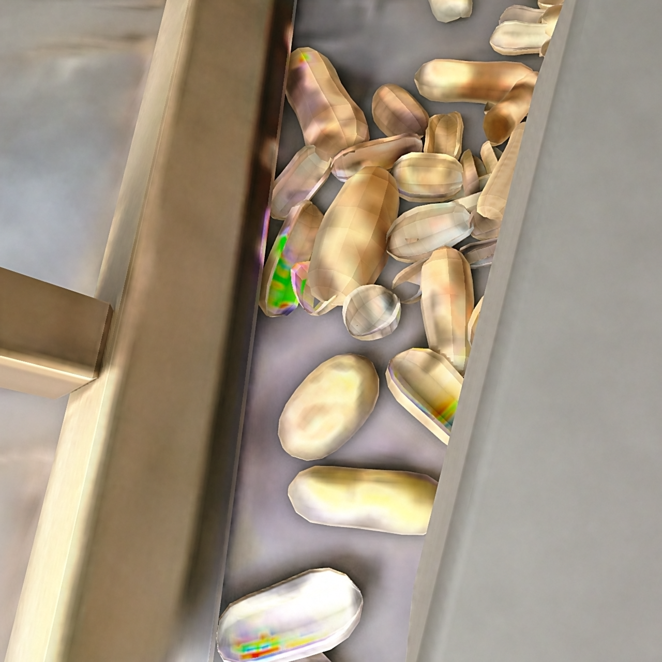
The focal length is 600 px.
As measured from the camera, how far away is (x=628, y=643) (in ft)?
0.181

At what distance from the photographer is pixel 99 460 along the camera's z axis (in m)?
0.128

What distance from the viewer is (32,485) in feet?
0.563

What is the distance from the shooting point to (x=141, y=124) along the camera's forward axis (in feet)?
0.587

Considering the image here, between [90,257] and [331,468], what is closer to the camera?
[331,468]

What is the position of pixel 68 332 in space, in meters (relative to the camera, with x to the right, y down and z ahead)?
(-0.059, 0.000, 0.135)

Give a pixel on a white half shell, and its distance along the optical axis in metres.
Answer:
(283, 615), 0.151 metres

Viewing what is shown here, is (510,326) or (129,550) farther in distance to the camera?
(129,550)

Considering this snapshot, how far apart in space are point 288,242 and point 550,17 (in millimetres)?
117

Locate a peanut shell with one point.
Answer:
[348, 407]

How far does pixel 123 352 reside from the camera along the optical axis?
138 millimetres

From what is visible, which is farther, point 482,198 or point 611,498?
point 482,198

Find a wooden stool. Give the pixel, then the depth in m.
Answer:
(106, 577), 0.123 m

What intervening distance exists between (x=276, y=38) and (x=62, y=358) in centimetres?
13.0

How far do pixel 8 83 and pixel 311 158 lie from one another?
0.425ft

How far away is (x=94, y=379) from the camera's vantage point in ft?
0.456

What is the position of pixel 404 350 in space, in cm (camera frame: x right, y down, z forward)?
(2.2, 0.6, 17.8)

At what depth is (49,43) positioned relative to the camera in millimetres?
242

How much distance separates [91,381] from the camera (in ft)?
0.461

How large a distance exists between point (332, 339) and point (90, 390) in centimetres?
7.1
